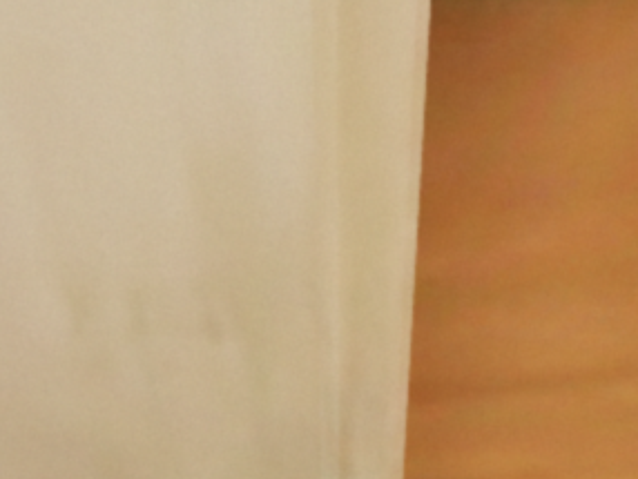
I need to know: is pixel (137, 384) nearer the camera than pixel (63, 56) is? Answer yes or no. -> no
I need to know: is pixel (344, 81) nearer the camera than pixel (36, 310) is? Answer yes or no. -> yes
Give the depth of pixel (308, 150) relative to the camera. (Unit: metres) -> Pixel (308, 150) has a depth from the camera of 0.07 metres.
